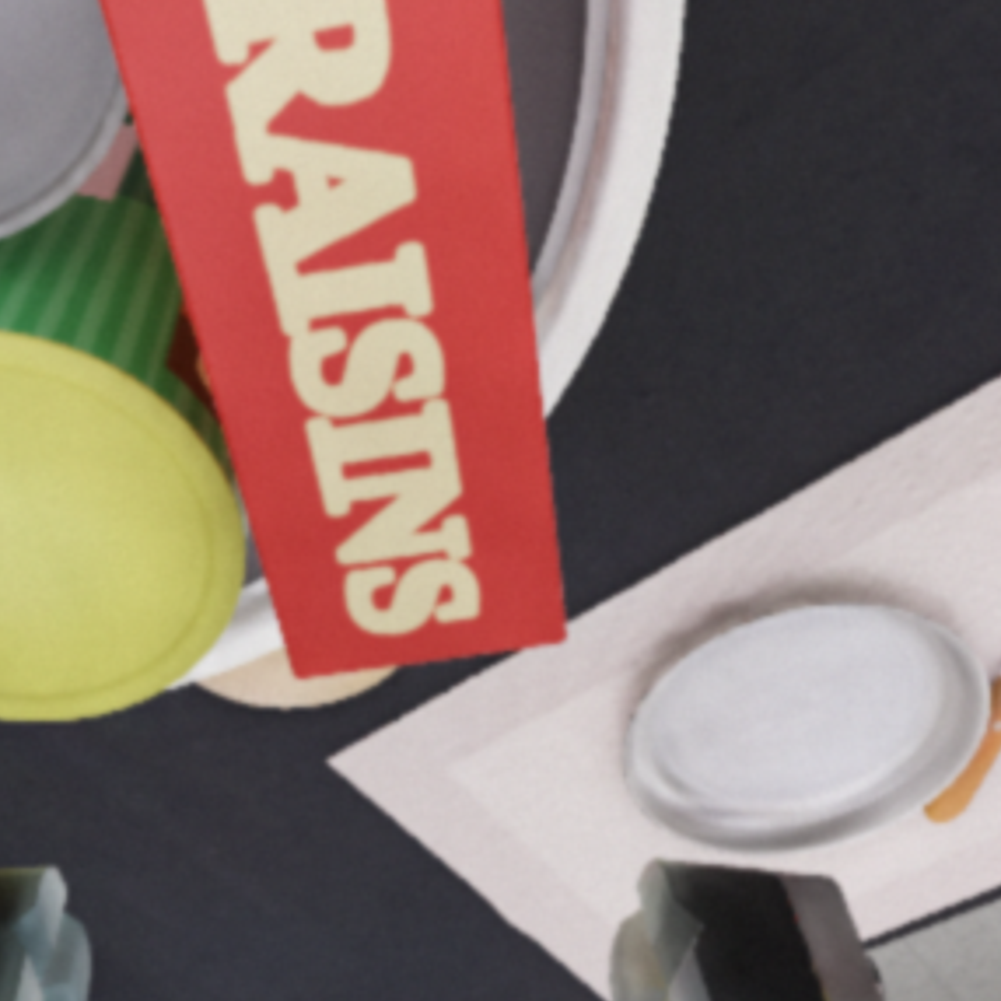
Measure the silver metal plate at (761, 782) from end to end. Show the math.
True size ≈ 16.3 cm
Endpoints: (626, 728), (987, 728)
Size in pixels = 987 - 626 = 361 px
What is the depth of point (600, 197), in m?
0.220
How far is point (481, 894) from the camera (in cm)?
63.7
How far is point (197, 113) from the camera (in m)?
0.103
